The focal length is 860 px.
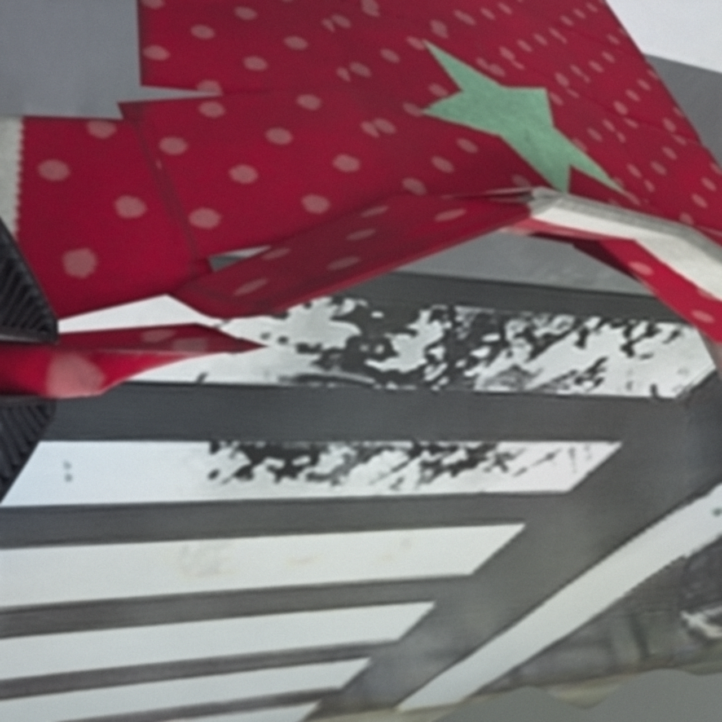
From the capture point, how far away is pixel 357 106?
0.31 meters

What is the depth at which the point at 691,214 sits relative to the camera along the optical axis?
0.41m

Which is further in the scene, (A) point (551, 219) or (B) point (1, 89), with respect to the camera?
(B) point (1, 89)

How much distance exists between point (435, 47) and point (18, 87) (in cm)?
132.1

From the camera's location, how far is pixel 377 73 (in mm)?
340

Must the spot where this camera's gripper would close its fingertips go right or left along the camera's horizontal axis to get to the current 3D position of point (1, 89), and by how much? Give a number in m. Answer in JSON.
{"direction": "left", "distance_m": 0.545}

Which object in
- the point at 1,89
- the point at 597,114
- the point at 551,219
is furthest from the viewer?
the point at 1,89

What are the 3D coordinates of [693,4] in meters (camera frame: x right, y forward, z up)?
(0.277, 0.715, 0.296)

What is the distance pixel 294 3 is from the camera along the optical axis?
14.02 inches

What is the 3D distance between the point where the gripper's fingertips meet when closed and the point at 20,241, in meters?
0.06

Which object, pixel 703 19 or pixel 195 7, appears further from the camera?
pixel 703 19

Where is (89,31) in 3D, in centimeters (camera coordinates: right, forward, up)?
(-45.3, 143.4, 55.0)

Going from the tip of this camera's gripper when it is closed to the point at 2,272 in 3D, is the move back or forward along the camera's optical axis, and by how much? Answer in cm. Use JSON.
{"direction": "back", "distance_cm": 2.3}

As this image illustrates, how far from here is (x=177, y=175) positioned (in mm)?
269

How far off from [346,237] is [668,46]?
0.62 metres

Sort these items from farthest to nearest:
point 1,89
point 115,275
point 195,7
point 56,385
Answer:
point 1,89, point 195,7, point 115,275, point 56,385

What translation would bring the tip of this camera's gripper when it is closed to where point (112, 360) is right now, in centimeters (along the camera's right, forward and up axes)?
(2.3, 0.4, 0.2)

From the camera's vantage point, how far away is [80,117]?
27.3 cm

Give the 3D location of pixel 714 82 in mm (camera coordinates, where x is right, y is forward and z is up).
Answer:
(759, 1843, 597)

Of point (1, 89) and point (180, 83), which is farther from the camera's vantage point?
point (1, 89)

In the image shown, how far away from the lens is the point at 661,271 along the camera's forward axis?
311mm

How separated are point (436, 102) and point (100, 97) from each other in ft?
4.44

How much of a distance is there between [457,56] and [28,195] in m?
0.21

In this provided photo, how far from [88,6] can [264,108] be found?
1269mm

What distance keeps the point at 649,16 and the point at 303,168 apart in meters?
0.55

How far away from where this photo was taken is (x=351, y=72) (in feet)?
1.09

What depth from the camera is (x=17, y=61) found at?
1.45 m
